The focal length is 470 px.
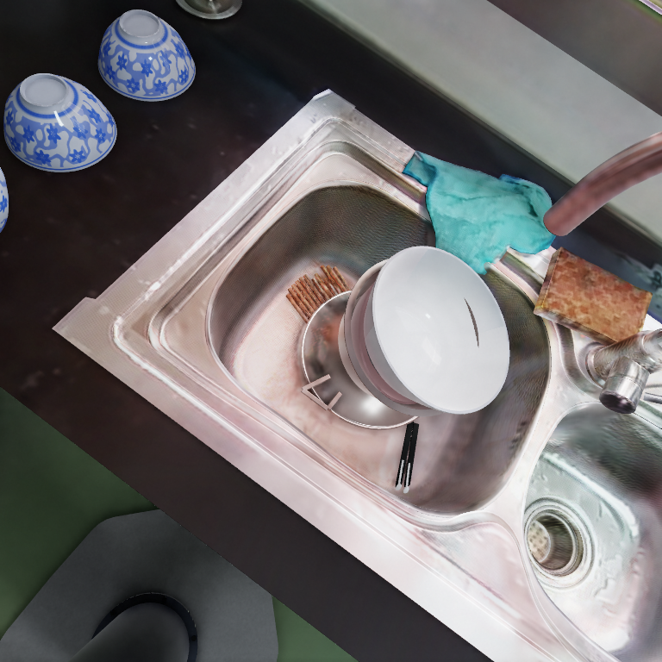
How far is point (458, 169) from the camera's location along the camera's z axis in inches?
24.15

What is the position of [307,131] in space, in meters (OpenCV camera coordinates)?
(-0.030, -0.250, 0.593)

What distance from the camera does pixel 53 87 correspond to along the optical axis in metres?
0.483

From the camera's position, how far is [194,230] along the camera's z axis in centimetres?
51.1

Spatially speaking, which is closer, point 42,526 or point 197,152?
point 197,152

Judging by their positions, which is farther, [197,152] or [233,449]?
[197,152]

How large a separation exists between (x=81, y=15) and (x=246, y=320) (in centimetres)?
43.0

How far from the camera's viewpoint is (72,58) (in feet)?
1.852

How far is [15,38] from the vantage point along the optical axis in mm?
558

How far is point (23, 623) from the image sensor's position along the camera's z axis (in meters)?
0.946

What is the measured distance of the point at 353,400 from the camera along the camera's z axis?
24.76 inches

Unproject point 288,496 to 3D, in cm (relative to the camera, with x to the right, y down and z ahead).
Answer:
(-3.9, 15.1, 43.1)

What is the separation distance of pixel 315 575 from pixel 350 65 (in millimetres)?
631

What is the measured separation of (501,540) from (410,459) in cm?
19.5

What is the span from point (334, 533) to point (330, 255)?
42.2cm

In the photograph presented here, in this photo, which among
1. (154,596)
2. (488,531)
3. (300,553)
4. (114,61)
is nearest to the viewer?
(300,553)

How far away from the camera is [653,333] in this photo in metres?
0.480
